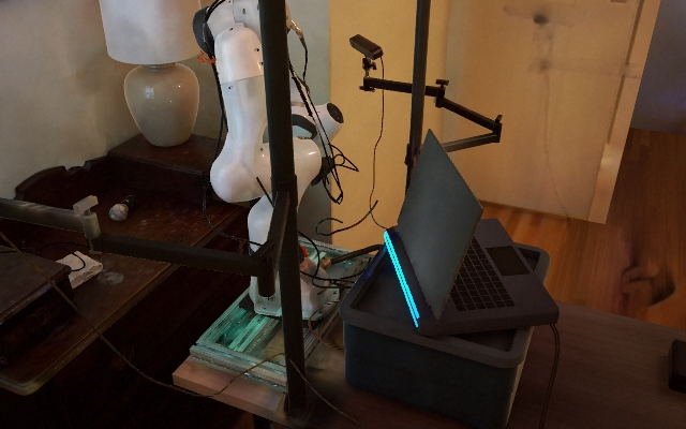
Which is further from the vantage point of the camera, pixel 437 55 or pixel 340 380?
pixel 437 55

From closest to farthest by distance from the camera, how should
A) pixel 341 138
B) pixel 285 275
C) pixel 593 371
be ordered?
pixel 285 275
pixel 593 371
pixel 341 138

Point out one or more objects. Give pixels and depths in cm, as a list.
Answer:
- folded cloth (83, 277): 158.0 cm
- laptop (461, 255): 105.6 cm
- storage tub (449, 386): 118.2 cm

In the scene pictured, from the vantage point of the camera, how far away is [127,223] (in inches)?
72.22

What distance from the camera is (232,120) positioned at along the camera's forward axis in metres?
1.284

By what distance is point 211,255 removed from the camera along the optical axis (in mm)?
771

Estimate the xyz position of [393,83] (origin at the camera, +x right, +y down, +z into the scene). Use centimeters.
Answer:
(14.8, -38.2, 178.8)

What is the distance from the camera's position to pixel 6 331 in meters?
1.325

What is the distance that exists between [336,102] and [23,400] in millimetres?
1268

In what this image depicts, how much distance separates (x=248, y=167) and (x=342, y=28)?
90.7 cm

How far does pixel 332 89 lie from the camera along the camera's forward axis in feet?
6.659

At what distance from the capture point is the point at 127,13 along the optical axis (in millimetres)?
1706

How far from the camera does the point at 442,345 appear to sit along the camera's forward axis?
1.130m

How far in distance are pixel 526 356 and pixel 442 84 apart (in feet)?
2.564

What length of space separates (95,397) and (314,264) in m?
0.621

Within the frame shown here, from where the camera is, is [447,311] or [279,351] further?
[279,351]

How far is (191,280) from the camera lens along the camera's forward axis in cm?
176.6

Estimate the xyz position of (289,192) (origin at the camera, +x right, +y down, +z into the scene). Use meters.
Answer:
(-0.083, -0.035, 0.967)
